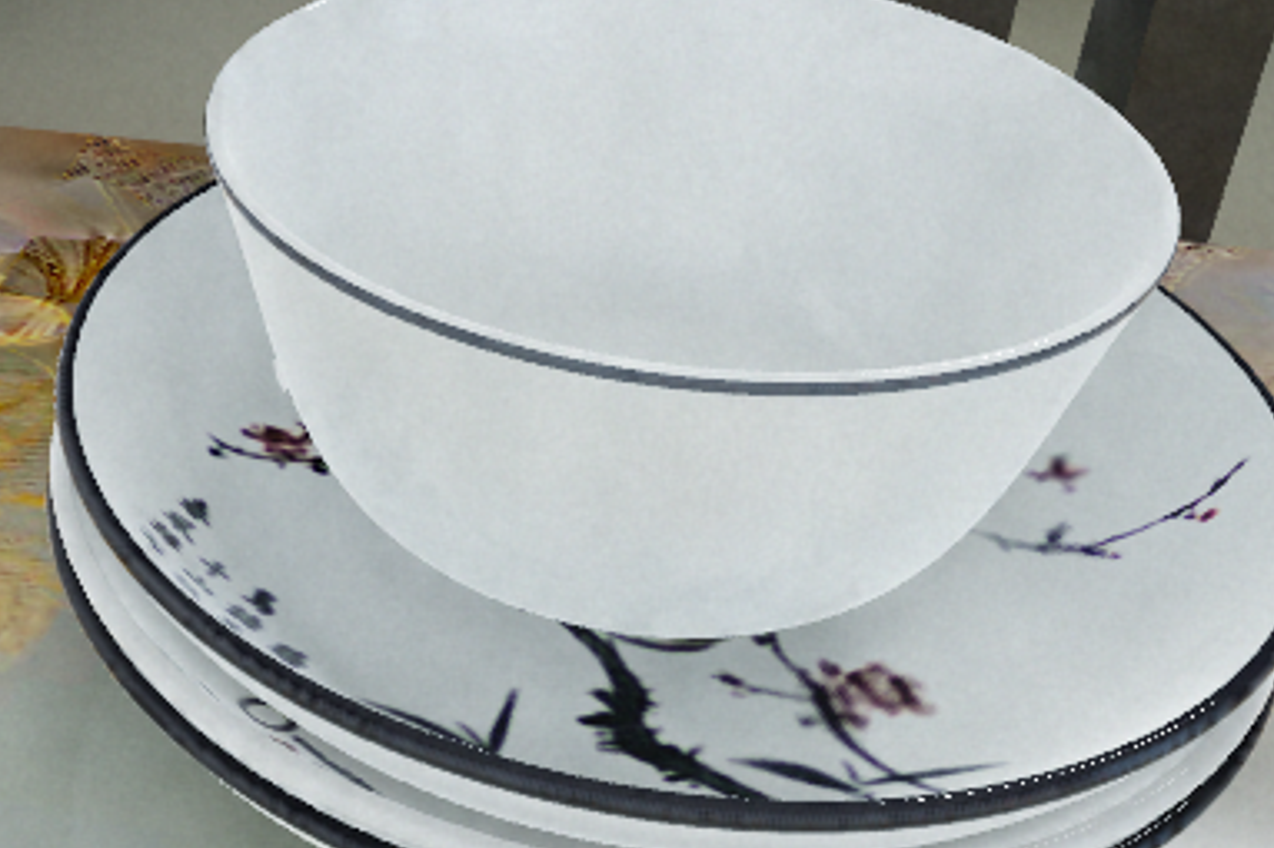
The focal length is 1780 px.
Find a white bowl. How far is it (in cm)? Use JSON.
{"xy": [849, 350], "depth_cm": 29.4}
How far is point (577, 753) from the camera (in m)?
0.234
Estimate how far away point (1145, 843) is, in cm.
21.2
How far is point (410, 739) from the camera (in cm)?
19.8
